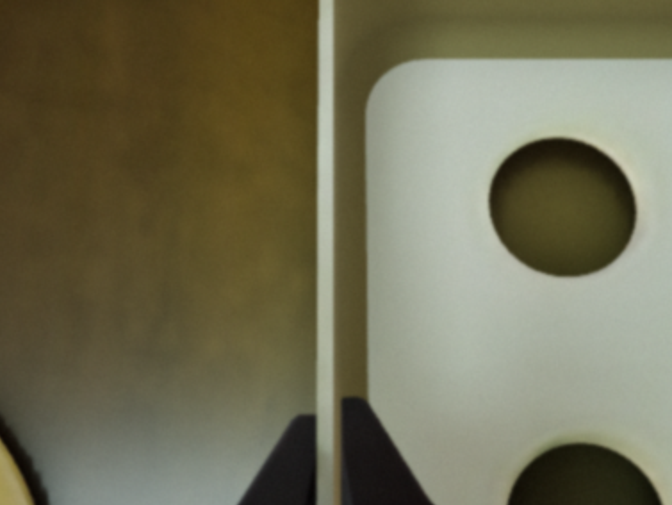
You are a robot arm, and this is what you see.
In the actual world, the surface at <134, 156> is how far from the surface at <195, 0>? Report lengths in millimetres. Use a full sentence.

In the real scene, the surface at <134, 156> and the surface at <195, 0> are separated by 47 mm, point to point.

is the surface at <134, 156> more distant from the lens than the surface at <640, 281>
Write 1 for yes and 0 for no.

1

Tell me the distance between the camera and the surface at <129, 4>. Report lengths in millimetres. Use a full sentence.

The camera's distance to the surface at <129, 4> comes out to 258 mm.

